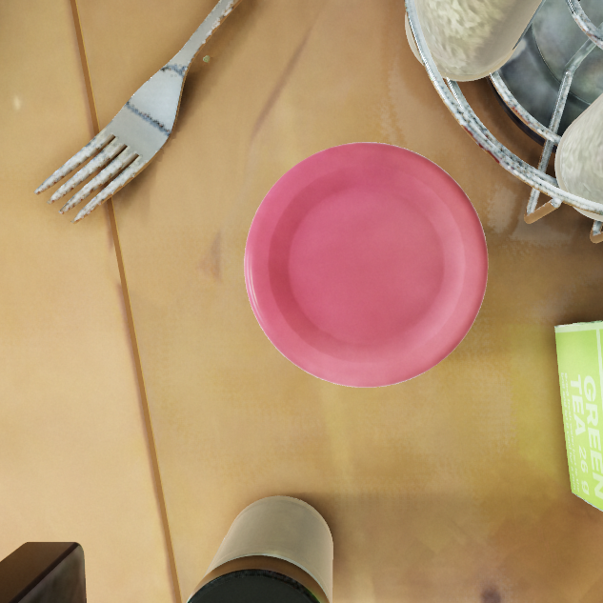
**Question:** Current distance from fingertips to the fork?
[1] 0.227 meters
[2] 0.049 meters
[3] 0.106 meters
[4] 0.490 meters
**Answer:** [1]

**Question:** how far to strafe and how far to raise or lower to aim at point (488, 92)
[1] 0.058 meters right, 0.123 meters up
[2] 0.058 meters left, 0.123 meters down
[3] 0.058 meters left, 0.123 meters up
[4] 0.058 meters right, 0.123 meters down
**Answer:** [1]

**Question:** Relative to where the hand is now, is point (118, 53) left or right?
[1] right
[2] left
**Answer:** [2]

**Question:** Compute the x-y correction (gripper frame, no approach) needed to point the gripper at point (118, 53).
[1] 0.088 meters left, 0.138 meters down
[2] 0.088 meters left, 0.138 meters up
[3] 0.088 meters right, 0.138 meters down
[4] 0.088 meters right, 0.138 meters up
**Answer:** [2]

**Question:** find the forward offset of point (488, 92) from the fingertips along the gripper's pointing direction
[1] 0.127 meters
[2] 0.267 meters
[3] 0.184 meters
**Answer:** [3]

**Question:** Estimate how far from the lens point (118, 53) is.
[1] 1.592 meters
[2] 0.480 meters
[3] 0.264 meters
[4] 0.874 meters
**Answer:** [3]

